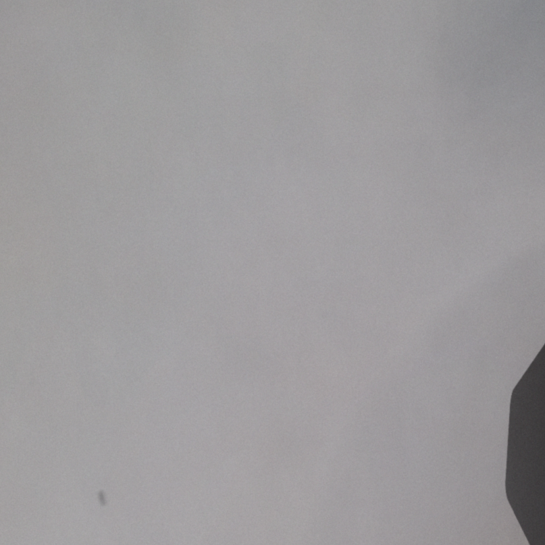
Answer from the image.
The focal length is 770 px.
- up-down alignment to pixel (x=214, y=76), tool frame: Up: 3.8 centimetres
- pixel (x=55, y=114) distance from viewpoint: 20.4 centimetres
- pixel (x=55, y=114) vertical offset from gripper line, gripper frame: Up: 2.8 centimetres
